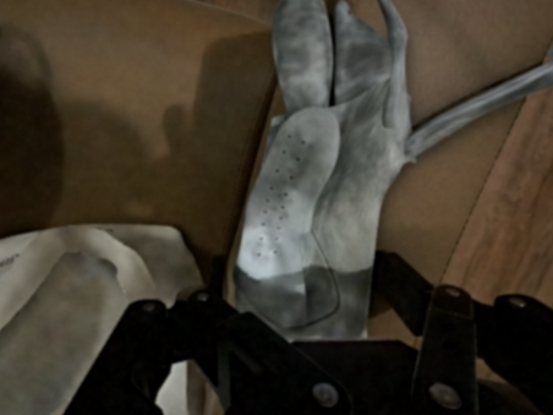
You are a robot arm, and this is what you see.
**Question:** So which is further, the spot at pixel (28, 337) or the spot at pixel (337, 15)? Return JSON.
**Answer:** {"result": "spot at pixel (28, 337)"}

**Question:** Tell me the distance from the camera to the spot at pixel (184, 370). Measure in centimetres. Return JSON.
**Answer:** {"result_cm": 25.1}

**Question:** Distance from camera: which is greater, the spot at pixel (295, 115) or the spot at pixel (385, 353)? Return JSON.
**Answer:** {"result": "spot at pixel (295, 115)"}

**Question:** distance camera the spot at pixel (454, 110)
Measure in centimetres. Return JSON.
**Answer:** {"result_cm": 14.2}

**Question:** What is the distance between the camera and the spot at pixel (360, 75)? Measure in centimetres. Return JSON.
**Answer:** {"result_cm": 13.8}

